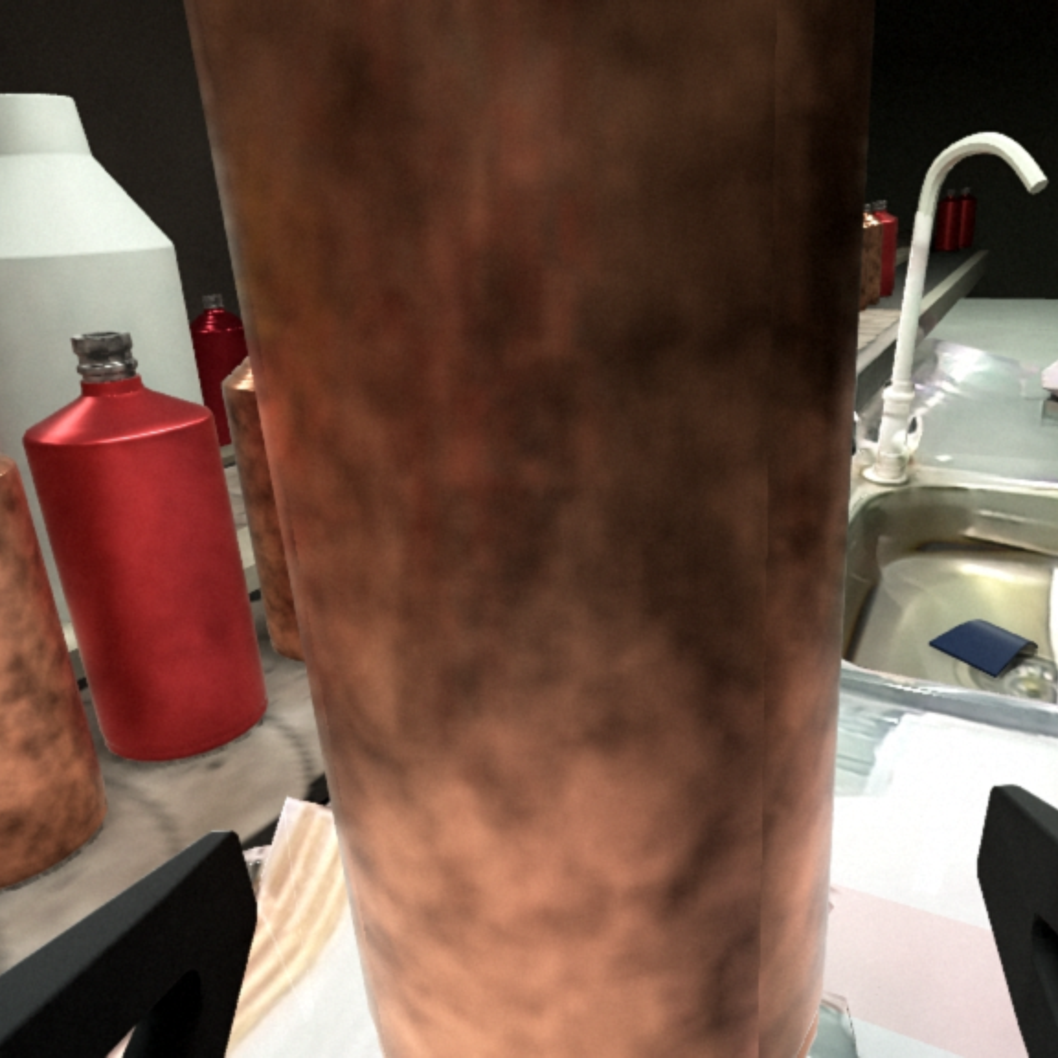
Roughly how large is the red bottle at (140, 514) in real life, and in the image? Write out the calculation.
Physical span ≈ 20.4 cm
Edge pixels: (92, 332), (204, 752)
Apparent span = √((204 − 92)² + (752 − 332)²) = 435 px
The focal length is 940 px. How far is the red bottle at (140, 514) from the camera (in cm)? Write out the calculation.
Depth = focal length × physical span ÷ apparent span = 940 × 20.4 ÷ 435 = 44.1 cm
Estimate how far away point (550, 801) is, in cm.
10.9
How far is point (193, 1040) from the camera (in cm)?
9.8
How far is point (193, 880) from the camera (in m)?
0.098
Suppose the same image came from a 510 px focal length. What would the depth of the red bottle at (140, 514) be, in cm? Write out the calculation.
Depth = focal length × physical span ÷ apparent span = 510 × 20.4 ÷ 435 = 23.9 cm
